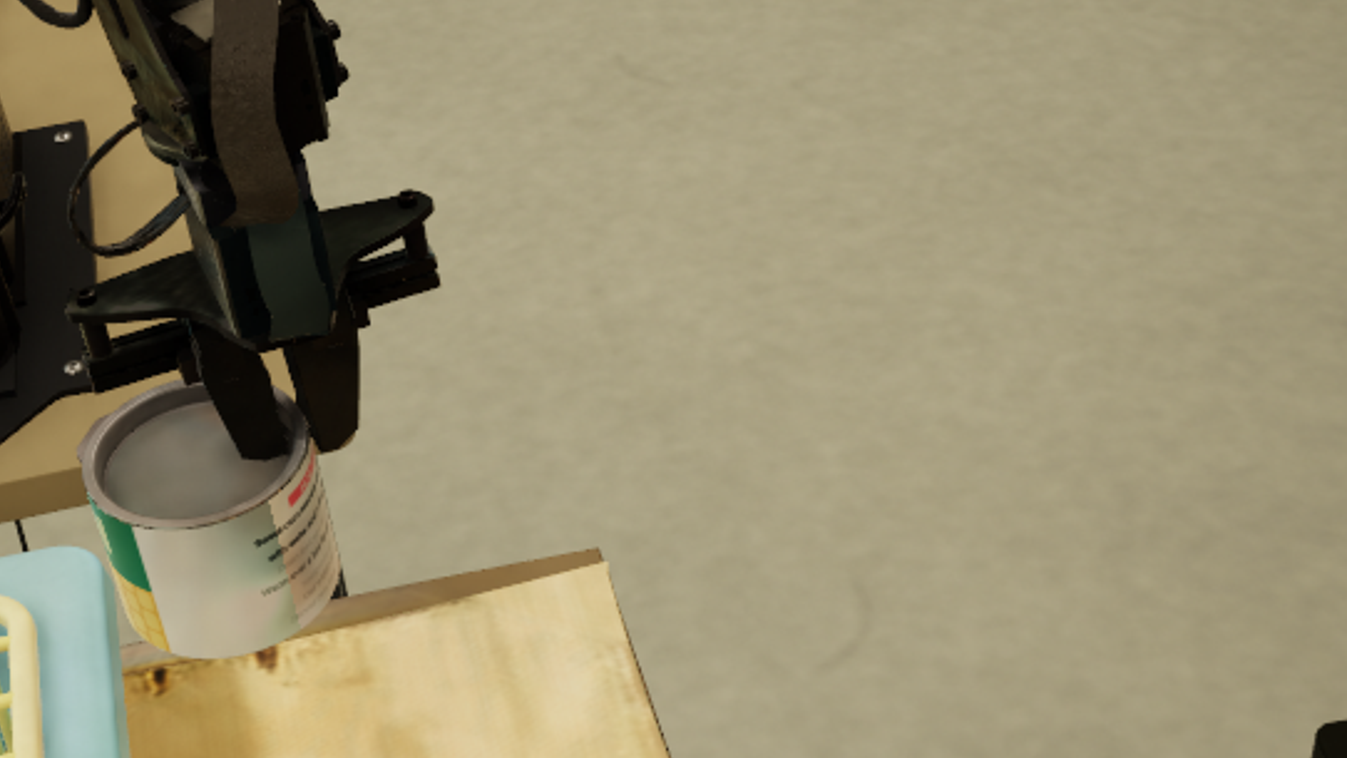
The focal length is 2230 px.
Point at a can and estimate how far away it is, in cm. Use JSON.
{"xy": [242, 560], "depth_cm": 62.2}
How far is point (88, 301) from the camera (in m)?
0.587
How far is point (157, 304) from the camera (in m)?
0.585
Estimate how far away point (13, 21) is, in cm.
121.1
